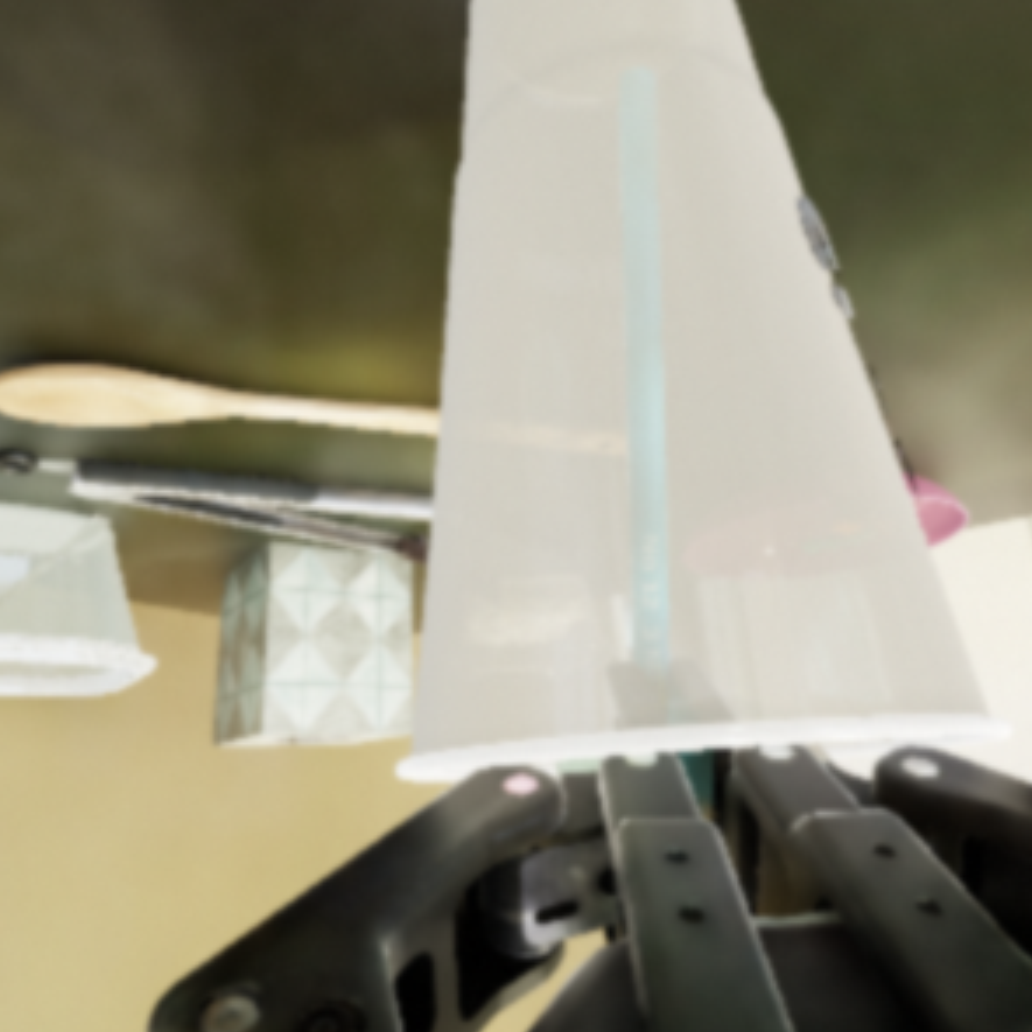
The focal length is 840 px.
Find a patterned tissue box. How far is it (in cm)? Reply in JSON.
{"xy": [313, 683], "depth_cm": 56.6}
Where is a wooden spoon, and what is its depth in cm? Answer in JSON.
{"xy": [26, 393], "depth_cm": 34.7}
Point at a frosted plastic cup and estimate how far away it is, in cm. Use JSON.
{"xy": [690, 320], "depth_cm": 12.4}
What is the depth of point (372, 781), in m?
0.944
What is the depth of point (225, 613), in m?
0.643
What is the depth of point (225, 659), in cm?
62.5
